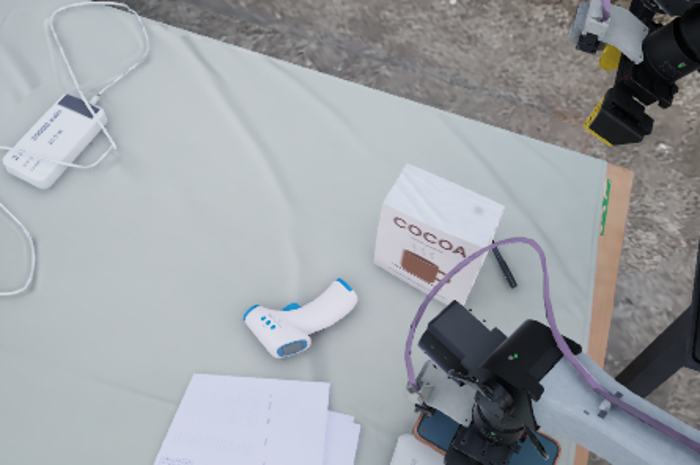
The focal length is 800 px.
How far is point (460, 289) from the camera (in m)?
1.044
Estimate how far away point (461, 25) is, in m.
1.940
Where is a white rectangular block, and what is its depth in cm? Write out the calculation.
Location: (49, 135)
Edges: (40, 156), (87, 107)
Span in the image = √((87 - 40)² + (156 - 107)²) = 68 px
Actual span ≈ 10.2 cm
Distance = focal length · actual span / span in the image = 800 · 10.2 / 68 = 120.0 cm
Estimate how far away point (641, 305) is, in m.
1.646
